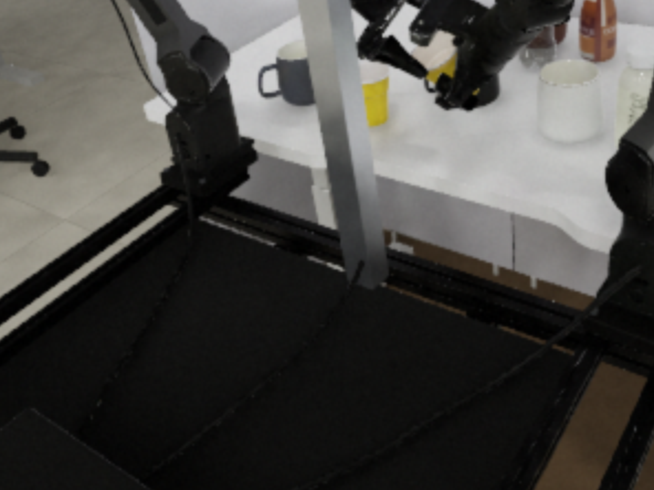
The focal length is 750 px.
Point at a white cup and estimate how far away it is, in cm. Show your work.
Pixel: (573, 89)
Endpoints: (536, 101), (602, 101)
Span in the image = 602 - 536 = 66 px
Actual span ≈ 8.6 cm
Distance from the camera = focal length · actual span / span in the image = 750 · 8.6 / 66 = 97.7 cm
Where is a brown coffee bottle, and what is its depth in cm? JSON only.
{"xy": [597, 43], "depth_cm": 121.4}
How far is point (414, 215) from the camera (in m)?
1.942
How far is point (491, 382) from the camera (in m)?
0.689
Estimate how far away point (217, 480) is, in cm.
64.8
